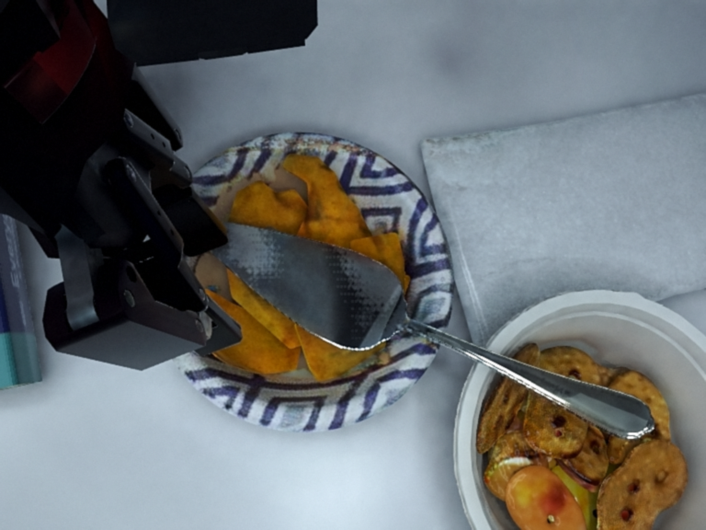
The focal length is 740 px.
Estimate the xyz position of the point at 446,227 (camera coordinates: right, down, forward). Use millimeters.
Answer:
(52, -21, 410)

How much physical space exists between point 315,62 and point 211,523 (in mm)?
259

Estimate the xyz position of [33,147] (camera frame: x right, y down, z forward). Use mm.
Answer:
(-88, -32, 201)

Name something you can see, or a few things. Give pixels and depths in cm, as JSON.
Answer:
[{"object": "silver cake server", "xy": [351, 285], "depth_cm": 36.9}]

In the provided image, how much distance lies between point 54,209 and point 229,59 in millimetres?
226

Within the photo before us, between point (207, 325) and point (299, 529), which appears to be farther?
point (299, 529)

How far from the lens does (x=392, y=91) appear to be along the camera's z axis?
43.2 cm

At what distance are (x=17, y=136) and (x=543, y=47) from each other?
0.346 metres

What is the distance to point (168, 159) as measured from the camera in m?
0.288

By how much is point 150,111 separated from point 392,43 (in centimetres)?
18.3

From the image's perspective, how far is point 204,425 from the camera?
374 millimetres

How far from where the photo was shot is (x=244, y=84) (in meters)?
0.418

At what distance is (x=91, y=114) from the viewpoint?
21.2 cm

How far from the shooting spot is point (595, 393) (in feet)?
1.067

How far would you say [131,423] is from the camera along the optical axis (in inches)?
14.51

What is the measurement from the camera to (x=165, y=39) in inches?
6.03

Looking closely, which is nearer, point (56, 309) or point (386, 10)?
point (56, 309)

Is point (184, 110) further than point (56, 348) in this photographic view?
Yes
